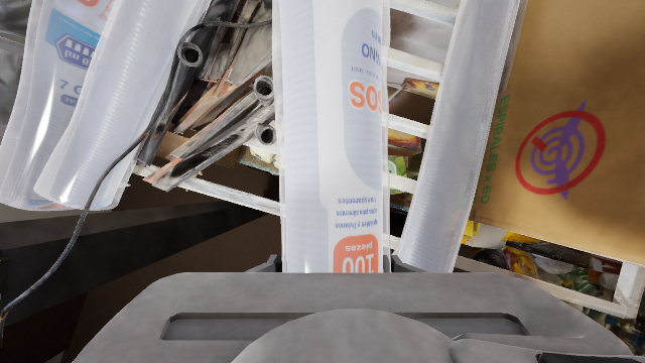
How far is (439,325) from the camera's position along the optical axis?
10.1 cm

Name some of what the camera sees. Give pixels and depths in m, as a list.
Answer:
- cable (33, 286): 0.294 m

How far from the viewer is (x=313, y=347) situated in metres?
0.054

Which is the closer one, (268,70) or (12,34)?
(12,34)

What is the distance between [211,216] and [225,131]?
0.889 m

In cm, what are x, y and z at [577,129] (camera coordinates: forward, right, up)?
(22.2, 22.9, 4.7)

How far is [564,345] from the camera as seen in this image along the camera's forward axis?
76mm

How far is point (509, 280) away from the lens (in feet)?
0.426

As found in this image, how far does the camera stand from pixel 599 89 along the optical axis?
0.212m

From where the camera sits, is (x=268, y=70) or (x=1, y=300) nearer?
(x=1, y=300)

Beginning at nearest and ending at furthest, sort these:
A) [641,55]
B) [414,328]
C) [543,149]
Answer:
[414,328] → [641,55] → [543,149]

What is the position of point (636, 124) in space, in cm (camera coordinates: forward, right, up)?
(18.1, 22.9, 4.1)

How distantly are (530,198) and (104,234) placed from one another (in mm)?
802

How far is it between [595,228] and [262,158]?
0.859 metres

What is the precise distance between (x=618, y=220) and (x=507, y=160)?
0.431 ft

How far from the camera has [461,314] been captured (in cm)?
10.6

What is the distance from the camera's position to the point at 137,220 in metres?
0.730

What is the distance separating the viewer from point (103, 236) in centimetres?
57.9
